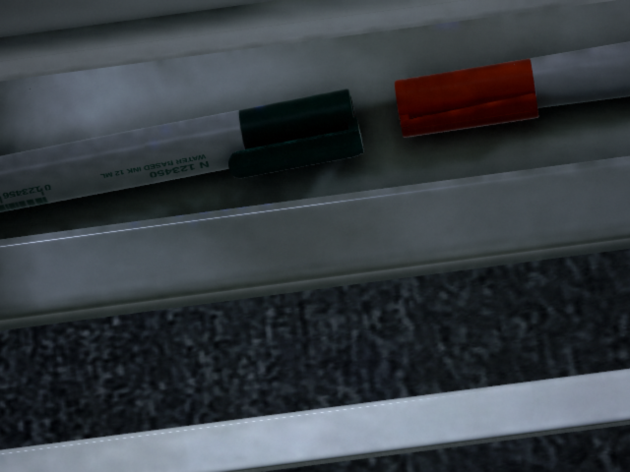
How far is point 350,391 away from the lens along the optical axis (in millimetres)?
1496

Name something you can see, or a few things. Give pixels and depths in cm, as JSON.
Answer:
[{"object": "marker", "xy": [203, 135], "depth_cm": 83.3}]

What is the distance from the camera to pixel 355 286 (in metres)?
1.51

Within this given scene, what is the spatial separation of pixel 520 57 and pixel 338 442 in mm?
463

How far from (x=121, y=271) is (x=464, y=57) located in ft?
0.42

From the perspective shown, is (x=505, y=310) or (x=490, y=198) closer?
(x=490, y=198)

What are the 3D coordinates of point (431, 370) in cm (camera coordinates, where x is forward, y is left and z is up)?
(149.4, -6.4, -7.4)

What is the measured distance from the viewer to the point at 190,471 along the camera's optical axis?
50.53 inches

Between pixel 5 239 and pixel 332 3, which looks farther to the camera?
pixel 5 239

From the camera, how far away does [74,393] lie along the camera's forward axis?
1509mm

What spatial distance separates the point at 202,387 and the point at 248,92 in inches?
26.22

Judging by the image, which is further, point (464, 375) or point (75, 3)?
point (464, 375)

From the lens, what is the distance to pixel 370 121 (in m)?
0.85

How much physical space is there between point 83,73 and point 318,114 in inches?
3.14

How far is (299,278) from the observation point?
0.81m

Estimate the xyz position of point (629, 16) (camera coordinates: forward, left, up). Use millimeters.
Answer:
(845, -98, 68)

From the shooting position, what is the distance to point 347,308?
150.4 centimetres

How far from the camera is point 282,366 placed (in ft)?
4.93
